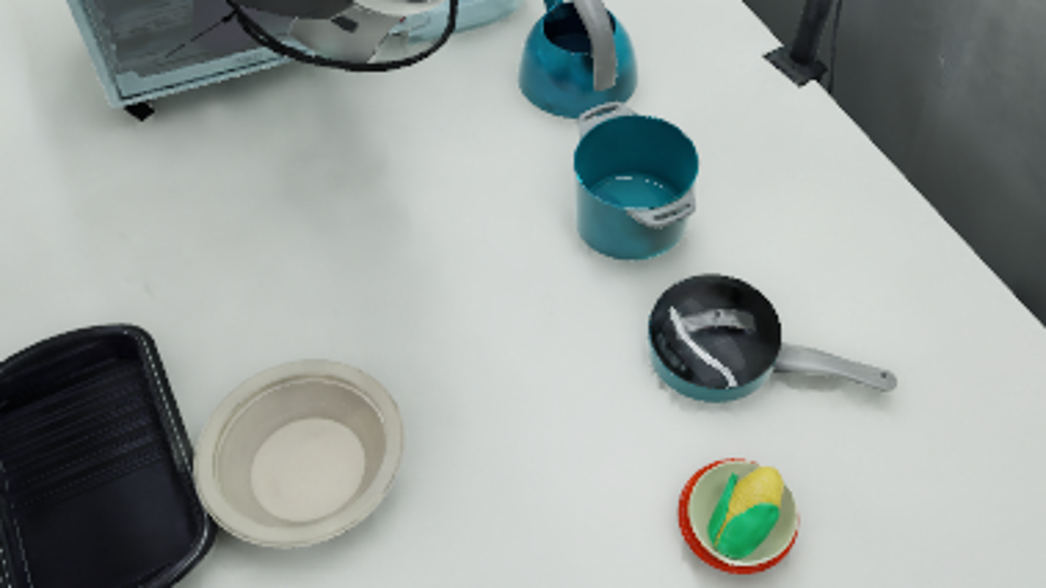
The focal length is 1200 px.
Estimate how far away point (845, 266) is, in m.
1.101
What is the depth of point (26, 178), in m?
1.135
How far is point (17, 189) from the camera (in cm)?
112.6
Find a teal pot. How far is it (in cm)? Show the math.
Pixel: (611, 216)
Endpoints: (636, 113), (636, 258)
Apparent size = 258 - 113 = 145 px
True size ≈ 13.4 cm
Distance = focal length · true size / apparent size = 1200 · 13.4 / 145 = 110.9 cm
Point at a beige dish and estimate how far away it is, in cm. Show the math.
Pixel: (269, 434)
Endpoints: (195, 452), (402, 452)
Apparent size = 402 - 195 = 207 px
True size ≈ 15.8 cm
Distance = focal length · true size / apparent size = 1200 · 15.8 / 207 = 91.6 cm
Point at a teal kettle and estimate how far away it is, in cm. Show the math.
Pixel: (591, 73)
Endpoints: (529, 30), (634, 53)
Apparent size = √((634 - 529)² + (53 - 30)²) = 107 px
True size ≈ 10.7 cm
Distance = focal length · true size / apparent size = 1200 · 10.7 / 107 = 120.0 cm
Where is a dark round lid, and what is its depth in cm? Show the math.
Pixel: (721, 324)
Endpoints: (648, 331), (780, 331)
Apparent size = 780 - 648 = 132 px
True size ≈ 11.1 cm
Distance = focal length · true size / apparent size = 1200 · 11.1 / 132 = 100.9 cm
